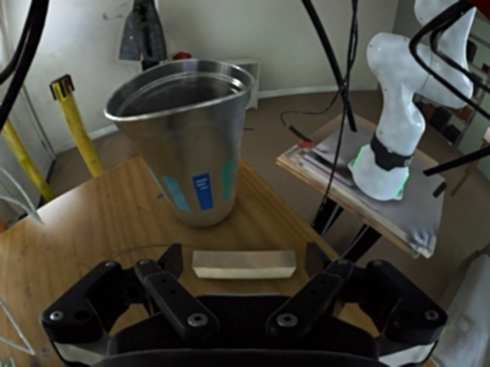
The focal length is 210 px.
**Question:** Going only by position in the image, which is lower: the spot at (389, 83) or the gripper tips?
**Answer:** The gripper tips.

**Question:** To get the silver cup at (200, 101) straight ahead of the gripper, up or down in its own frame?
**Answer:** Up.

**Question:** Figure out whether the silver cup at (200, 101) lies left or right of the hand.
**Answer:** Left.

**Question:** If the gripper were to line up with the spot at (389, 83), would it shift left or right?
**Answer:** Right.

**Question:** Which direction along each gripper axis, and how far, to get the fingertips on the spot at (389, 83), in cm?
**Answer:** 29.0 centimetres right, 23.8 centimetres up, 19.1 centimetres forward.

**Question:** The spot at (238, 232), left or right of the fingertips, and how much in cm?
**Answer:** 0.5 centimetres left.

